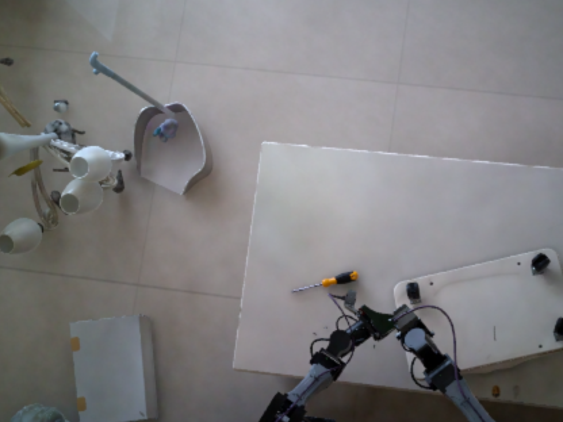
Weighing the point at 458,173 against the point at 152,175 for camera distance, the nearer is the point at 458,173.
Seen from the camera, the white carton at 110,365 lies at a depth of 3.7 m.
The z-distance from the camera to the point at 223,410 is 3.7 m.
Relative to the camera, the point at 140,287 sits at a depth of 3.9 m.
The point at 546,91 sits 3.7 m from the camera.
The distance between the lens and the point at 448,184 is 3.3 m.
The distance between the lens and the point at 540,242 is 3.2 m.
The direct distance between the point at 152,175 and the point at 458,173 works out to 1.2 m.
